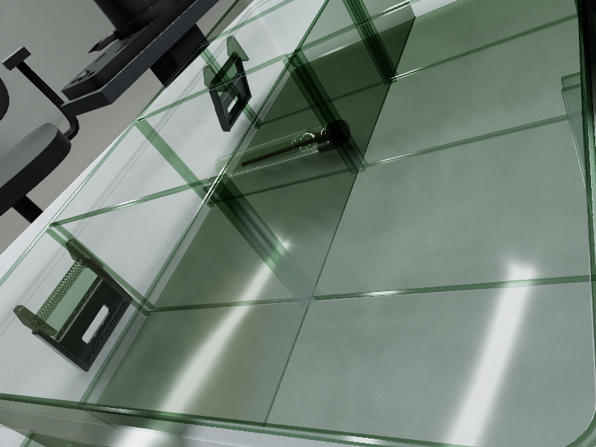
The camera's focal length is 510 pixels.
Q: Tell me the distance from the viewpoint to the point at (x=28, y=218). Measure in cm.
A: 156.3
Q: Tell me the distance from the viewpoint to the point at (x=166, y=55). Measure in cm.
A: 44.9
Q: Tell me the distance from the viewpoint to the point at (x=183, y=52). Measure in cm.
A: 45.4
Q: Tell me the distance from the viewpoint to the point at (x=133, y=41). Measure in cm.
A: 40.5
